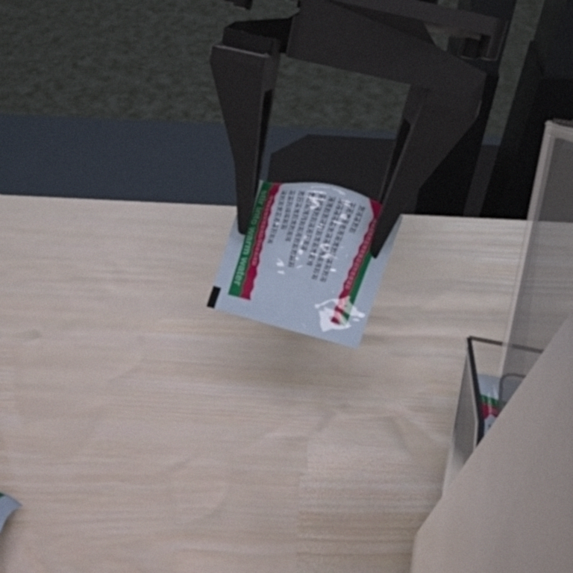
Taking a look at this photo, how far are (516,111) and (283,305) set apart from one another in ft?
2.26

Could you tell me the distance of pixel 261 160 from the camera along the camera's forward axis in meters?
0.31

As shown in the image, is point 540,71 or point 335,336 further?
point 540,71

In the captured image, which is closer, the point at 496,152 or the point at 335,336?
the point at 335,336

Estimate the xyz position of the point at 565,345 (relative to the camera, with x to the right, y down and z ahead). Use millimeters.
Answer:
(50, 10, 129)

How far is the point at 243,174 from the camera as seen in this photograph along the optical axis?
0.29 meters

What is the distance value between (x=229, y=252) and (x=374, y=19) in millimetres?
113

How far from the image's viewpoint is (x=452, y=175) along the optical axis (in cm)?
90.7

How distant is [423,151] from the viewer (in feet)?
0.88

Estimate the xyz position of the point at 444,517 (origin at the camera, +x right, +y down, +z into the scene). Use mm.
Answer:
(53, 78, 246)

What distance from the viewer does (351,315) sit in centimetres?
29.5

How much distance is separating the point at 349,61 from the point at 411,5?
0.091 feet

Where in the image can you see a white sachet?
[286, 250]

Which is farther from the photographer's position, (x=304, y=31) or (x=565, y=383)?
(x=304, y=31)

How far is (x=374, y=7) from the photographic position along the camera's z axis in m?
0.25

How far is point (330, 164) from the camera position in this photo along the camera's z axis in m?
1.24

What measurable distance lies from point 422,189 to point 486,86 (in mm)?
207

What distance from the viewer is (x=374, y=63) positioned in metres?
0.26
